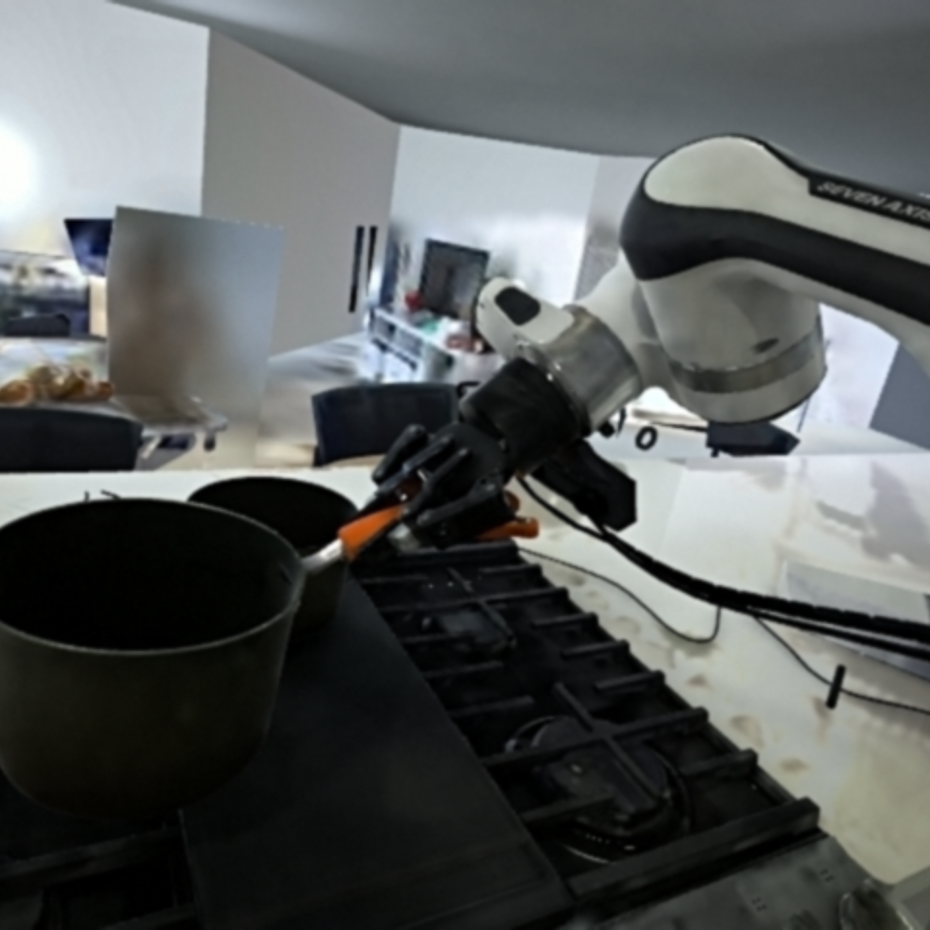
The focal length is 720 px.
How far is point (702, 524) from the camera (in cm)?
127.7
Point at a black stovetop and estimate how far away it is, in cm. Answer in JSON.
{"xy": [638, 876], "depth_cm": 50.4}
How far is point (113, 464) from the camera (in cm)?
124.1
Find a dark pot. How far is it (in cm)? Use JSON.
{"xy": [196, 611], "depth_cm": 54.0}
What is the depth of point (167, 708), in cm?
37.4
